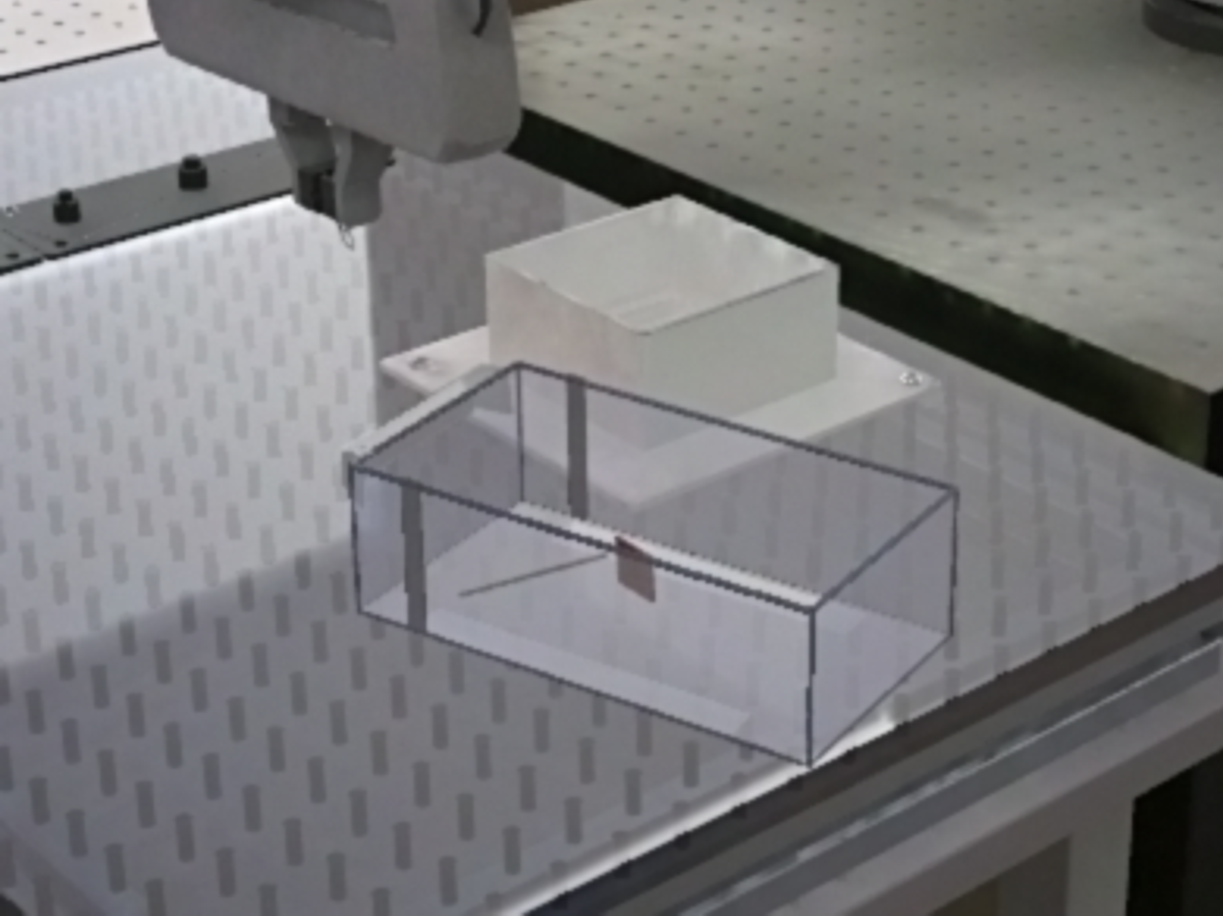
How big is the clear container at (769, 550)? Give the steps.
Real size ~ 22.2 cm
Opposite edges: (341, 468), (943, 644)
Size in the image = sqrt((943 - 341)**2 + (644 - 468)**2) = 627 px
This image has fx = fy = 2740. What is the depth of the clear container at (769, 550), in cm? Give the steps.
Distance = focal length * real size / size in the image = 2740 * 22.2 / 627 = 97.0 cm
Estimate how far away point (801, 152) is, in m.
1.404
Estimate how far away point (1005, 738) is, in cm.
100.8
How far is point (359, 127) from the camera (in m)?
1.014
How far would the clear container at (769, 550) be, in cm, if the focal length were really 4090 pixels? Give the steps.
Distance = focal length * real size / size in the image = 4090 * 22.2 / 627 = 144.8 cm
